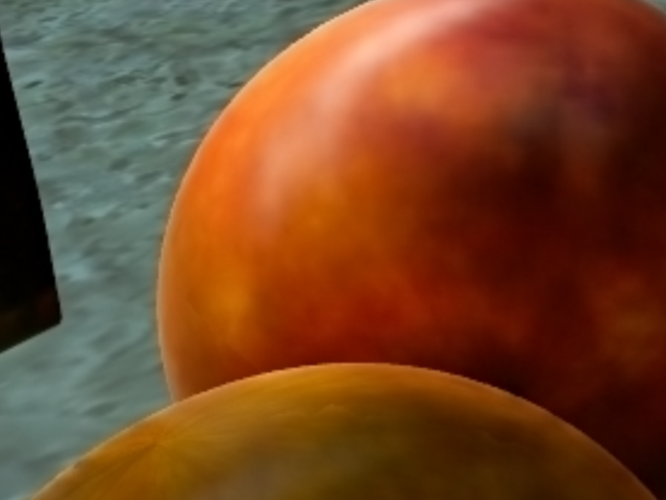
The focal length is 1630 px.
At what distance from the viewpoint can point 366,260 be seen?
14.3cm

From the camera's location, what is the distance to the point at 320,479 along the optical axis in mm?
104

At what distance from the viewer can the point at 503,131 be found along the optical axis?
5.63 inches

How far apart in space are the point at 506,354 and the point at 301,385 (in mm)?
31

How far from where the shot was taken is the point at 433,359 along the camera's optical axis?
144mm

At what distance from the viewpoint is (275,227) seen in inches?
5.84

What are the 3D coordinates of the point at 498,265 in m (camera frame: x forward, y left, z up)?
(0.141, -0.014, -0.001)

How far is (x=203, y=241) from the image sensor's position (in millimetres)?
155

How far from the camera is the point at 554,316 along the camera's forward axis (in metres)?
0.142

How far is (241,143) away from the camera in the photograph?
0.512ft

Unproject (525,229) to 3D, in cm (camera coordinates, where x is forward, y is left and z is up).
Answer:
(14.1, -1.7, 0.2)

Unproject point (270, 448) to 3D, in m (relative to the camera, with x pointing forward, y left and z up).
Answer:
(0.108, 0.004, -0.013)

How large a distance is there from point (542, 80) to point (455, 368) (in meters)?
0.027

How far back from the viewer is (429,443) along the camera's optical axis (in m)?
0.108
